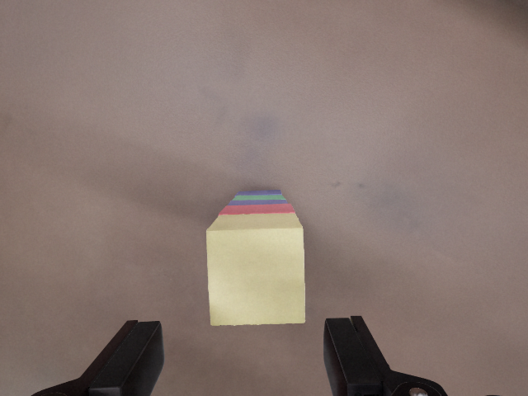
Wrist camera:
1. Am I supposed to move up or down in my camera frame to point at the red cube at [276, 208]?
up
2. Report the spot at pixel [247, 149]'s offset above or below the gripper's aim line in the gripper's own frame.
up 88 millimetres
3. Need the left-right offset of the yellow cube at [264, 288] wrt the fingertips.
right 9 millimetres
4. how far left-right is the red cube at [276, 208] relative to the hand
right 19 millimetres
